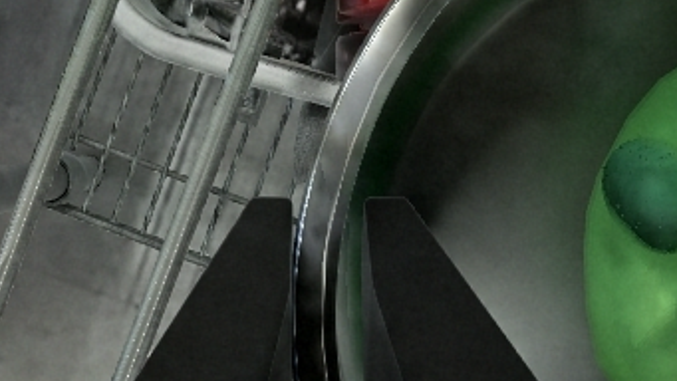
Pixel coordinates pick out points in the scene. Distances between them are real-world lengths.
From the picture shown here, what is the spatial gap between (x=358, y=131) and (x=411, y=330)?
0.82 inches

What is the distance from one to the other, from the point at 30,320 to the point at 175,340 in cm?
82.1

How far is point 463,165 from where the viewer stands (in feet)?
0.44

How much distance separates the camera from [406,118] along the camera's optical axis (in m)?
0.13

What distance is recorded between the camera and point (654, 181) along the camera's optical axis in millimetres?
106

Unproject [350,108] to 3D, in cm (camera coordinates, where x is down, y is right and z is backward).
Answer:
(-0.7, 0.1, -10.5)

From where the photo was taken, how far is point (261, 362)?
8.9 centimetres

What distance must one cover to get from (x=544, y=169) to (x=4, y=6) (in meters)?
0.79

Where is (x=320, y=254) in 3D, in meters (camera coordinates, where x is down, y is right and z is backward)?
(0.006, -0.002, -0.105)

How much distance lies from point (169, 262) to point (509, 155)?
0.05m

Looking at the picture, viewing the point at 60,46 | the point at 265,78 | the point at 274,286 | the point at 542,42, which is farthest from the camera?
the point at 60,46

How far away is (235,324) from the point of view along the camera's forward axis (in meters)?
0.09

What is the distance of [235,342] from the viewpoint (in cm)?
9.1

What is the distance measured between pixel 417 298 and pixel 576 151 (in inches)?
1.85

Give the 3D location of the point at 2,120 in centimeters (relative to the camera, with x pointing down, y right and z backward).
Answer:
(-5.4, -25.5, -86.7)

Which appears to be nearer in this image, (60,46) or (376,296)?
(376,296)

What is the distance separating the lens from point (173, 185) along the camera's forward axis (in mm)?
875

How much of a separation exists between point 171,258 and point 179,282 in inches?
29.05

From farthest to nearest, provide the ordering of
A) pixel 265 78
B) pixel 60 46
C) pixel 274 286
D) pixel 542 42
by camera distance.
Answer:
pixel 60 46 → pixel 265 78 → pixel 542 42 → pixel 274 286

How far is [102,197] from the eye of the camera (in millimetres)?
873

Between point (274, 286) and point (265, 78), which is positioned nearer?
point (274, 286)

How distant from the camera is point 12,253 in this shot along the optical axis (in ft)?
0.49

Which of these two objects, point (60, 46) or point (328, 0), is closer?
point (328, 0)
